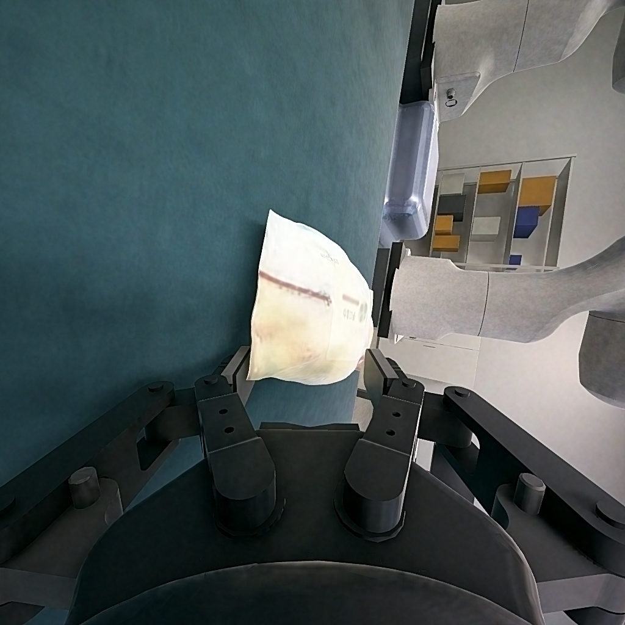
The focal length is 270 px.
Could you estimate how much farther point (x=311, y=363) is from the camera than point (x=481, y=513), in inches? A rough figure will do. 4 in
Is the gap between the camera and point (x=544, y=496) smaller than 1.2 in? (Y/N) N
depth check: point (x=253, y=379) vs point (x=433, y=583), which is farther point (x=253, y=379)
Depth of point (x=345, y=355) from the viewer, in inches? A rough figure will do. 8 in
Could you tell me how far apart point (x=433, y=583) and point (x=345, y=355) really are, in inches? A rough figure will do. 7 in
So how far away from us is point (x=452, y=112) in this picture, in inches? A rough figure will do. 24 in
